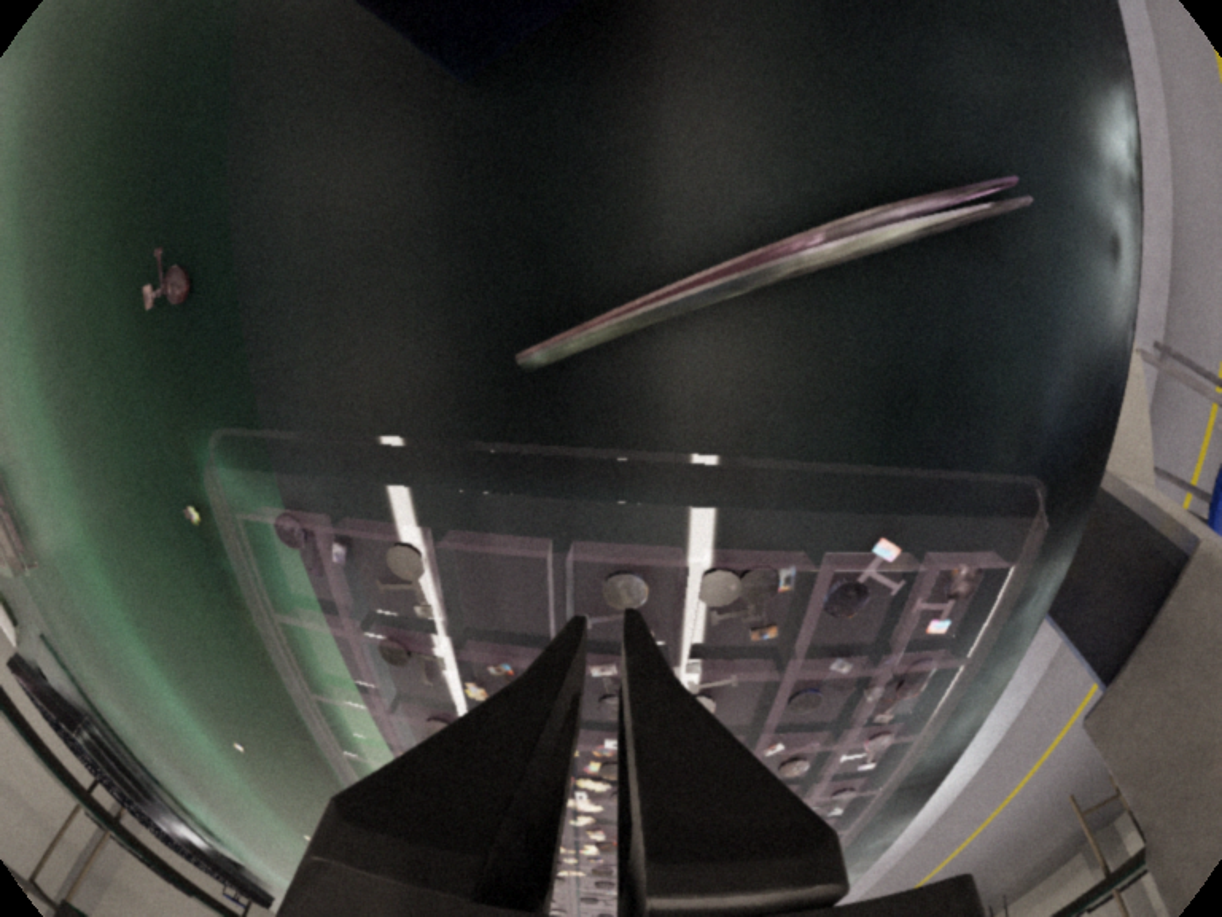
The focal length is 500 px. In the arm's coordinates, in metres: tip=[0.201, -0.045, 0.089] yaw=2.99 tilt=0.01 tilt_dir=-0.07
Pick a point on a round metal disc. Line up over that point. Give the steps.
Round metal disc: pixel (619, 594)
Where the gripper would land: (611, 571)
Offset right in the image ~ 0.002 m
Offset up in the image ~ -0.007 m
Image right, in the arm's axes = (cos(yaw), sin(yaw)) = (cos(2.99), sin(2.99)) = (-0.989, 0.151)
Image up, in the arm's axes = (-sin(yaw), cos(yaw)) = (-0.151, -0.989)
Move = offset right * image right + offset up * image up = 0.002 * (-0.989, 0.151) + (-0.007) * (-0.151, -0.989) = (-0.001, 0.007) m
Goal = tip + move = (0.201, -0.045) + (-0.001, 0.007) = (0.200, -0.038) m
Distance to move = sqrt((-0.001)**2 + 0.007**2) = 0.007 m
Lined up before moving (within 0.02 m)? 0.007 < 0.02, so yes
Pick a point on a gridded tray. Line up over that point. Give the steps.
Gridded tray: pixel (489, 537)
Where the gripper would land: (611, 571)
Offset right in the image ~ -0.030 m
Offset up in the image ~ 0.015 m
Image right, in the arm's axes = (cos(yaw), sin(yaw)) = (cos(2.99), sin(2.99)) = (-0.989, 0.151)
Image up, in the arm's axes = (-sin(yaw), cos(yaw)) = (-0.151, -0.989)
Move = offset right * image right + offset up * image up = -0.030 * (-0.989, 0.151) + 0.015 * (-0.151, -0.989) = (0.027, -0.019) m
Goal = tip + move = (0.201, -0.045) + (0.027, -0.019) = (0.228, -0.064) m
Distance to move = sqrt(0.027**2 + (-0.019)**2) = 0.033 m
Lined up before moving (within 0.02 m)? 0.033 >= 0.02, so no
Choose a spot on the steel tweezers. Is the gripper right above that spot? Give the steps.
Steel tweezers: pixel (791, 258)
Where the gripper would land: (611, 571)
Offset right in the image ~ 0.035 m
Offset up in the image ~ 0.082 m
Image right, in the arm's axes = (cos(yaw), sin(yaw)) = (cos(2.99), sin(2.99)) = (-0.989, 0.151)
Image up, in the arm's axes = (-sin(yaw), cos(yaw)) = (-0.151, -0.989)
Move = offset right * image right + offset up * image up = 0.035 * (-0.989, 0.151) + 0.082 * (-0.151, -0.989) = (-0.047, -0.076) m
Goal = tip + move = (0.201, -0.045) + (-0.047, -0.076) = (0.154, -0.121) m
Distance to move = sqrt((-0.047)**2 + (-0.076)**2) = 0.089 m
Lined up (within 0.02 m)? 0.089 >= 0.02, so no
